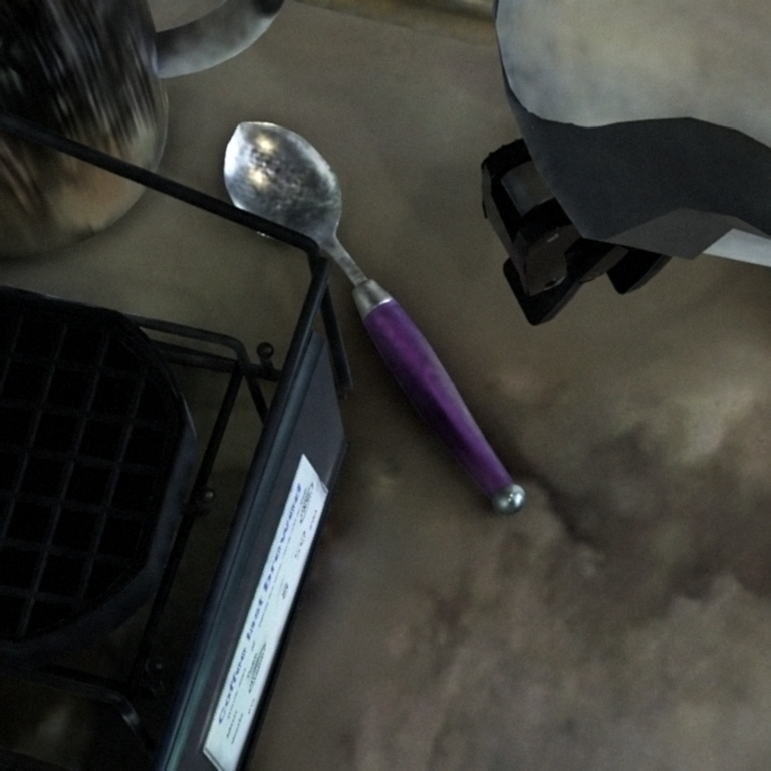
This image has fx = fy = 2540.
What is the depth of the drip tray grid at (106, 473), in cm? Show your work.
True size ~ 4.4 cm
Edge pixels: (15, 473), (166, 473)
Size in pixels = 166 - 15 = 151 px
Depth = focal length * true size / size in pixels = 2540 * 4.4 / 151 = 74.0 cm
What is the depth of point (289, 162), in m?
0.889
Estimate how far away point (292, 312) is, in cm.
87.1
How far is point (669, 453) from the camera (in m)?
0.846
